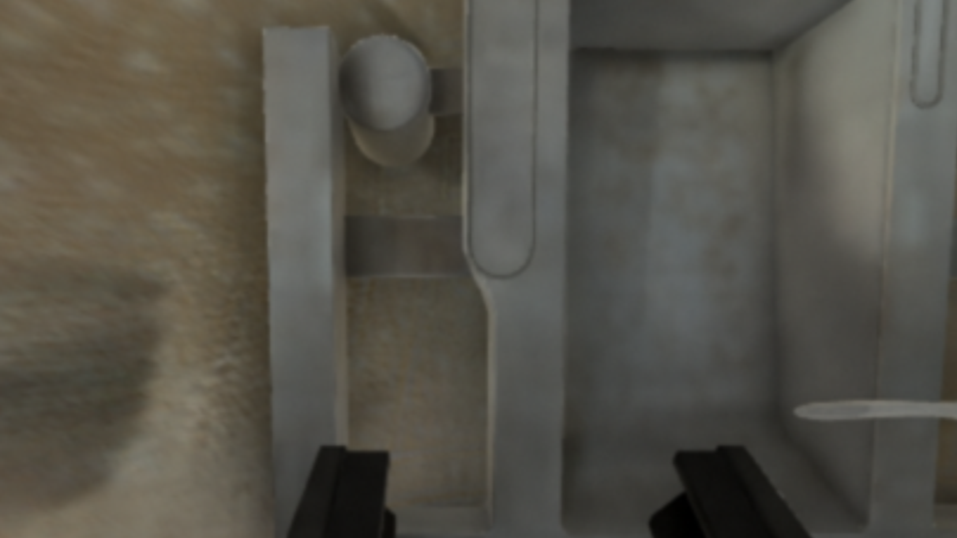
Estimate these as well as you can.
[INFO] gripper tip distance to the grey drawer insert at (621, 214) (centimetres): 9.9
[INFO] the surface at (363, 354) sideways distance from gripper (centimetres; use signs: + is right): -4.3
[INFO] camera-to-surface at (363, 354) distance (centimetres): 17.3
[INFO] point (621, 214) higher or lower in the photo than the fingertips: higher
